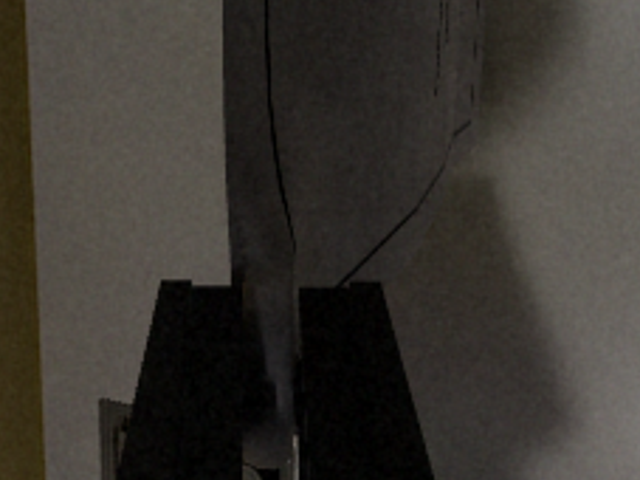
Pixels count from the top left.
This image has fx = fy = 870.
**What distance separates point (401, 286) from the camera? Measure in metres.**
The camera sees point (401, 286) at a depth of 0.485 metres.

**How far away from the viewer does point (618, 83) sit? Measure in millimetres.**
From the lens, point (618, 83) is about 418 millimetres away.

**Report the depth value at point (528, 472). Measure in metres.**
The distance from the camera to point (528, 472) is 0.492 metres.

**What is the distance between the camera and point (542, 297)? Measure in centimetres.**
The distance between the lens and point (542, 297) is 46.1 centimetres.

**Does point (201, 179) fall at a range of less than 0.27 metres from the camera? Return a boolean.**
false

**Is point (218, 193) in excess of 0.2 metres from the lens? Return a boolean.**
true

